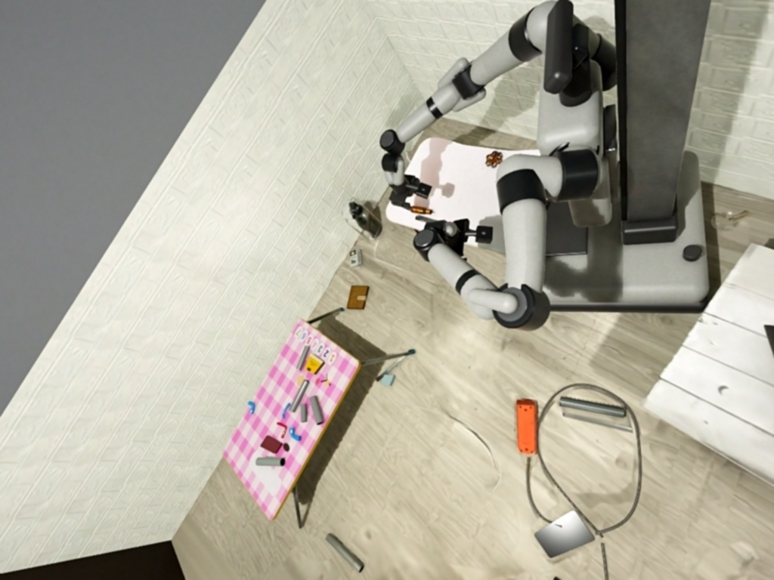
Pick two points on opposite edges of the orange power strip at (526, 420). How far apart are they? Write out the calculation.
True size ≈ 16.6 cm
Edge pixels: (526, 400), (526, 453)
Size in pixels = 453 − 400 = 53 px
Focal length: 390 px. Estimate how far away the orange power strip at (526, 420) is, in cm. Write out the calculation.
Distance = focal length × true size ÷ size in pixels = 390 × 16.6 ÷ 53 = 122.2 cm
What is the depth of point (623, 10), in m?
0.565
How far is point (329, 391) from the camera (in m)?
1.434
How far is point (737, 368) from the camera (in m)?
0.857
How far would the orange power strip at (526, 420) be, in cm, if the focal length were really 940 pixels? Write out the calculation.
Distance = focal length × true size ÷ size in pixels = 940 × 16.6 ÷ 53 = 294.4 cm
